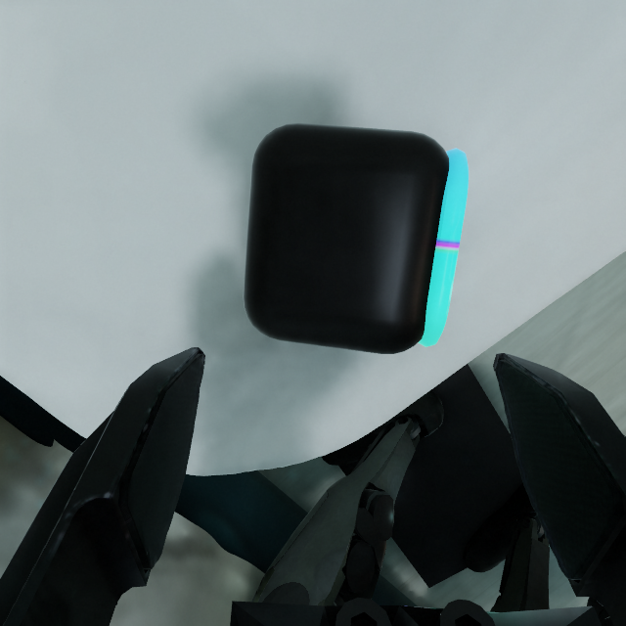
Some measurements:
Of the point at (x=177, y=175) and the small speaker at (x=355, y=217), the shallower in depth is the small speaker at (x=355, y=217).
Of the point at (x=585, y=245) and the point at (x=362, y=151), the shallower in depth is the point at (x=362, y=151).
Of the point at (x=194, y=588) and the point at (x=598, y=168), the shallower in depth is the point at (x=598, y=168).
